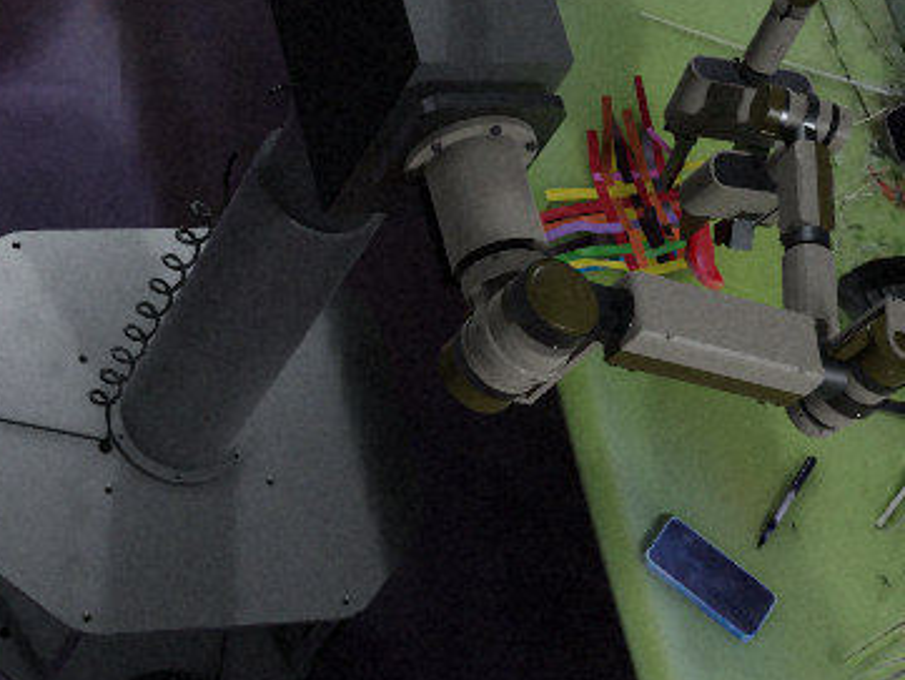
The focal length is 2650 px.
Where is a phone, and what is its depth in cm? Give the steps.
Location: (730, 610)
Edges: (654, 537), (764, 622)
Span in the image = sqrt((764 - 654)^2 + (622 - 537)^2) = 139 px
Real span: about 15.4 cm
Depth = focal length * real span / span in the image = 2650 * 15.4 / 139 = 293.6 cm
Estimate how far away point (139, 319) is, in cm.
346.1
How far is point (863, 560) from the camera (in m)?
3.08
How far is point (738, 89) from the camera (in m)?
3.01
